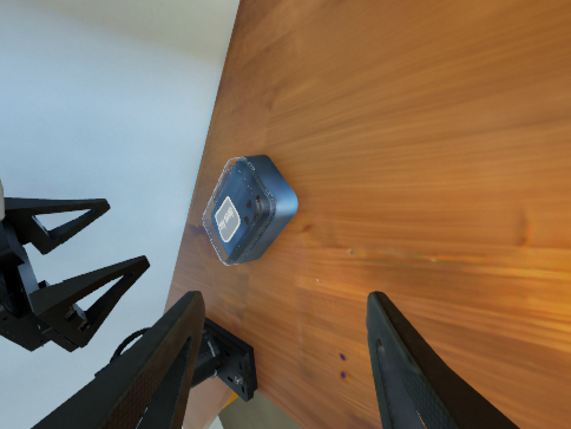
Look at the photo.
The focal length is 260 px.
The dark blue soap box at (234, 207) sits 11.0in from the camera.
The spot at (242, 351) and the spot at (85, 426) differ in depth, and the closer of them is the spot at (85, 426).
Between the spot at (91, 216) and the spot at (400, 418), the one that comes first in depth is the spot at (400, 418).
The camera is separated from the spot at (7, 234) by 8.5in.
A straight line from the dark blue soap box at (234, 207) to the spot at (369, 303) would be 8.1in long.
The camera sees the spot at (369, 303) at a depth of 3.8in.
From the look of it, the spot at (45, 326) is 7.5in from the camera.
The distance separating the spot at (242, 351) and the spot at (91, 216) is roughly 10.2in.
